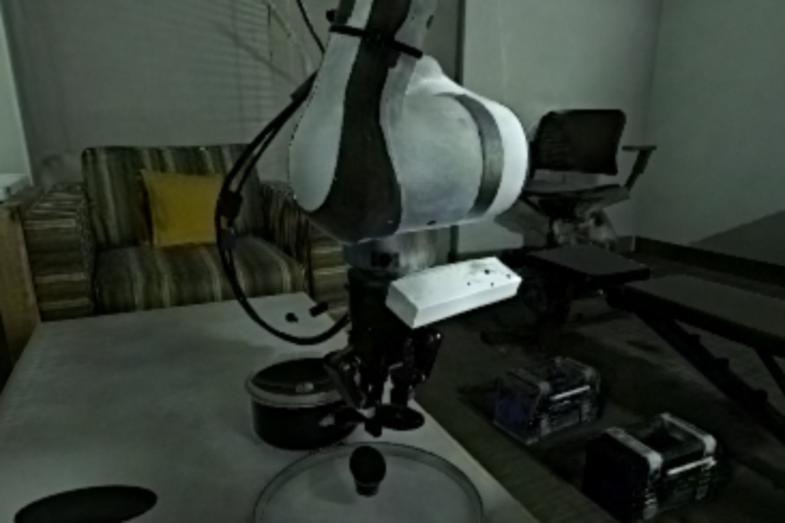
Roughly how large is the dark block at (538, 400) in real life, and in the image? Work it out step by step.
Physical size ~ 32.2 cm
Edges: (493, 414), (600, 383)
Apparent size = sqrt((600 - 493)**2 + (414 - 383)**2) = 111 px
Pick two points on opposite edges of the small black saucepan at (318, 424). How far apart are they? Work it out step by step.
Physical size ~ 13.2 cm
Edges: (251, 423), (358, 426)
Apparent size = sqrt((358 - 251)**2 + (426 - 423)**2) = 107 px
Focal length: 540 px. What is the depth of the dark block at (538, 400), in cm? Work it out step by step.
Distance from the camera = focal length * physical size / apparent size = 540 * 32.2 / 111 = 156.6 cm
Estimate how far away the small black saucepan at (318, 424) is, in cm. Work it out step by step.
Distance from the camera = focal length * physical size / apparent size = 540 * 13.2 / 107 = 66.6 cm
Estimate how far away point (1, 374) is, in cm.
127.1
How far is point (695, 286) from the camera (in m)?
1.54
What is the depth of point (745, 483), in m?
1.32
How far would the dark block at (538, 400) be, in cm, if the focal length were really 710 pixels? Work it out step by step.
Distance from the camera = focal length * physical size / apparent size = 710 * 32.2 / 111 = 206.0 cm
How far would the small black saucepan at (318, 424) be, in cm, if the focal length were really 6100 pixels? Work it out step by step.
Distance from the camera = focal length * physical size / apparent size = 6100 * 13.2 / 107 = 752.5 cm
